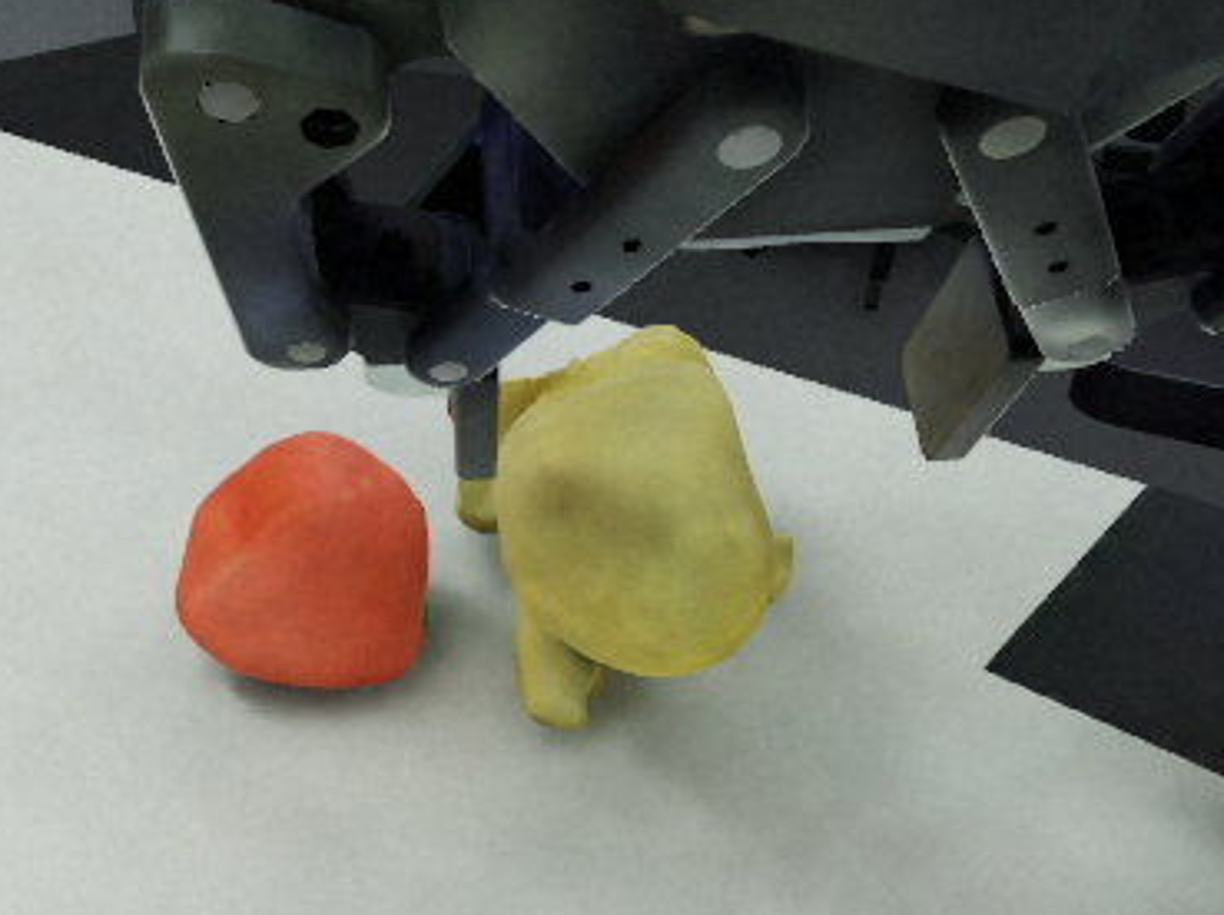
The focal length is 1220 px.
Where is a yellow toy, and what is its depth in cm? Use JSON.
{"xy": [621, 455], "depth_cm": 21.0}
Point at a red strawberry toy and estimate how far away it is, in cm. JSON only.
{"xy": [333, 551], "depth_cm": 23.5}
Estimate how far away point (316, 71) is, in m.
0.113
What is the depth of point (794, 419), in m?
0.366
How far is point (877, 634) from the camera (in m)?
0.274
